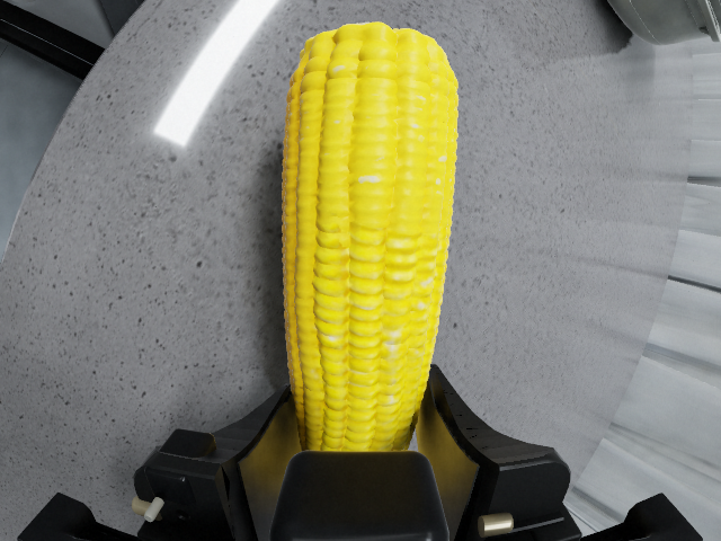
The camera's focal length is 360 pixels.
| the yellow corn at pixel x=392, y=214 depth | 8.1 cm. |
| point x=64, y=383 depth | 11.5 cm. |
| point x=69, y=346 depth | 11.5 cm. |
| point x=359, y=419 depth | 9.4 cm. |
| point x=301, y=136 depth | 8.2 cm. |
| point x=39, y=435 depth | 11.0 cm. |
